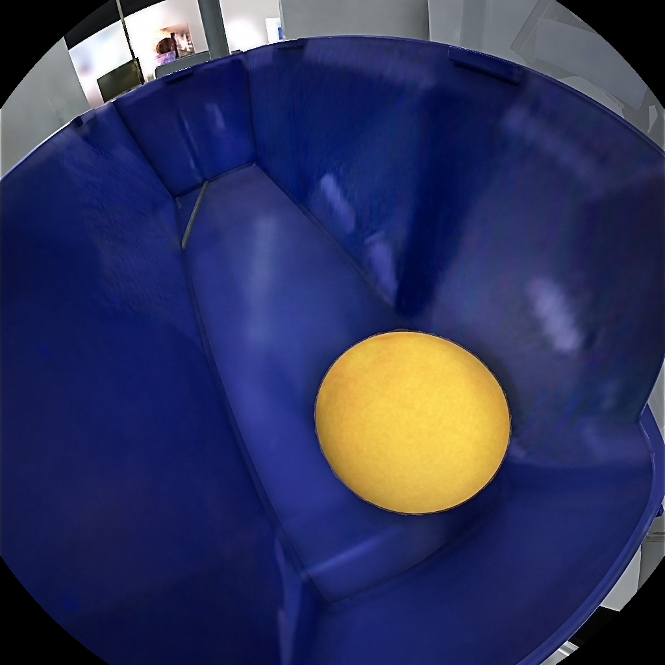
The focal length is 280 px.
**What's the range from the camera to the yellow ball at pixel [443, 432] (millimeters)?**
Roughly 58 millimeters.

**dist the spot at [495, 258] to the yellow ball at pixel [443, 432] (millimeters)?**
Roughly 57 millimeters.

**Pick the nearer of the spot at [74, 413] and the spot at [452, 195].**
The spot at [74, 413].

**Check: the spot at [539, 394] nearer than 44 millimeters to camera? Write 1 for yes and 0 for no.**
0

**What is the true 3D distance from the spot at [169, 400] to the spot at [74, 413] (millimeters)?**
Roughly 43 millimeters.

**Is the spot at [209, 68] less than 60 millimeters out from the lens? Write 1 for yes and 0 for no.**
0

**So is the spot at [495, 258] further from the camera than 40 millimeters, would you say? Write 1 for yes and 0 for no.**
1

